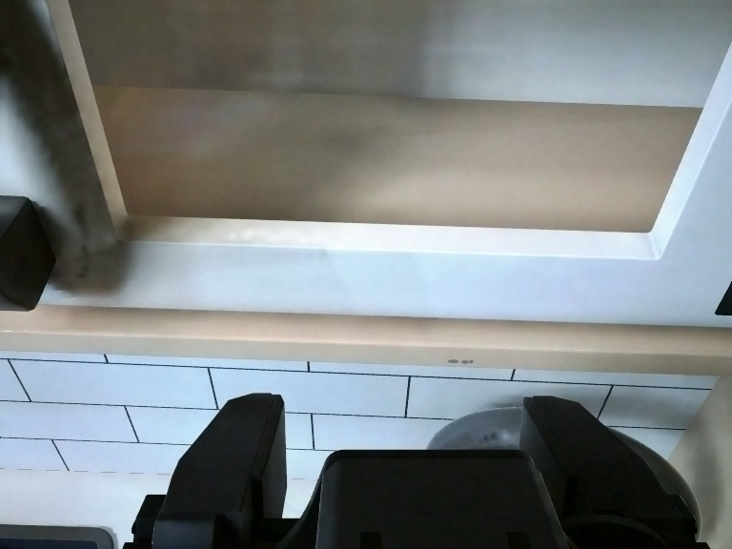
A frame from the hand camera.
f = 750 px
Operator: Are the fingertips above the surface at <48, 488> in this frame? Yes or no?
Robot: yes
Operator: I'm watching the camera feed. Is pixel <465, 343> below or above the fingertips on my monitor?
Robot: above
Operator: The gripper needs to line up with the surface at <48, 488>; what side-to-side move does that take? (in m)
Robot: left 0.194 m
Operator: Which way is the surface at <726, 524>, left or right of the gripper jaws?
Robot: right
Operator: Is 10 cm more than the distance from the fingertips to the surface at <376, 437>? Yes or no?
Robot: no
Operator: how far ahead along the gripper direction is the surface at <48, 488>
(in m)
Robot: ~0.222 m
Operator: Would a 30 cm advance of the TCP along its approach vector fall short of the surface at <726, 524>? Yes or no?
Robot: no
